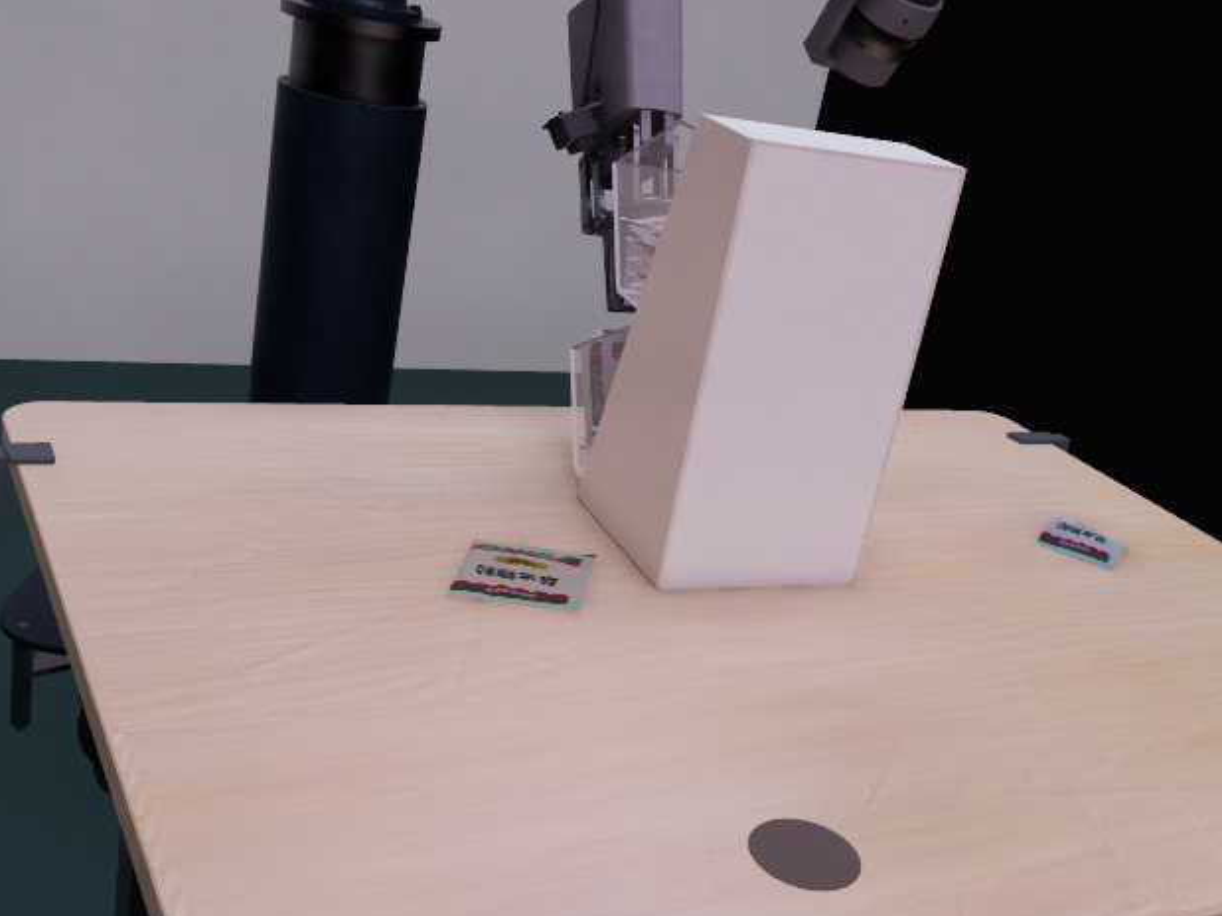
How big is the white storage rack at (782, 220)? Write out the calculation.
True size ≈ 26.0 cm
Opposite edges: (702, 588), (825, 132)
Apparent size = sqrt((825 - 702)^2 + (588 - 132)^2) = 472 px
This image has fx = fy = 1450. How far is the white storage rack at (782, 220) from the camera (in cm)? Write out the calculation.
Depth = focal length * true size / apparent size = 1450 * 26.0 / 472 = 79.9 cm
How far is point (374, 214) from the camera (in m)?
1.518
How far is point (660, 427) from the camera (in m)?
0.810
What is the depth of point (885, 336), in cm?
81.2
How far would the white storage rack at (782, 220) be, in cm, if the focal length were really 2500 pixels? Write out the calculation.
Depth = focal length * true size / apparent size = 2500 * 26.0 / 472 = 137.7 cm
